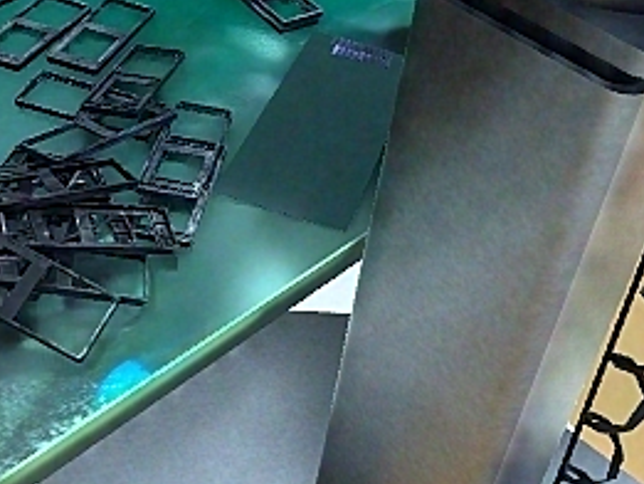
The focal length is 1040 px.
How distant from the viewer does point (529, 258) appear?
1.919 ft

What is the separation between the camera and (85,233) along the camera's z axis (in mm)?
770

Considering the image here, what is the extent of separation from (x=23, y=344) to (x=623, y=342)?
1026 millimetres

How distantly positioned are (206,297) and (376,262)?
0.152m

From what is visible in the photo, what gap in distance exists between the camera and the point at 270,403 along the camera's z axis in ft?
3.695

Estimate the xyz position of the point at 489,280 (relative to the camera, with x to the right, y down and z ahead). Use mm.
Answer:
(100, 22, 615)

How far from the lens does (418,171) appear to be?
24.25 inches

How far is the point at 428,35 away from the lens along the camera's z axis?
0.562 meters

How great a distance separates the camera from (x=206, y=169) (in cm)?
86.2

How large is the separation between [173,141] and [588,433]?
3.338 ft

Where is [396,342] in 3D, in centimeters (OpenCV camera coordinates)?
(5.0, 6.7, 70.5)

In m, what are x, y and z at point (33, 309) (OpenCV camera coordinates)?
(-0.202, 0.047, 0.743)

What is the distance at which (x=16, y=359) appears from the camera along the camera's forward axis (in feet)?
2.331

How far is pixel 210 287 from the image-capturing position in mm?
779

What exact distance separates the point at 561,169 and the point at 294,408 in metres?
0.643

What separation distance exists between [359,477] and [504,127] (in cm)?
36.3

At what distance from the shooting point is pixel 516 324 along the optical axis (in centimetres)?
61.6
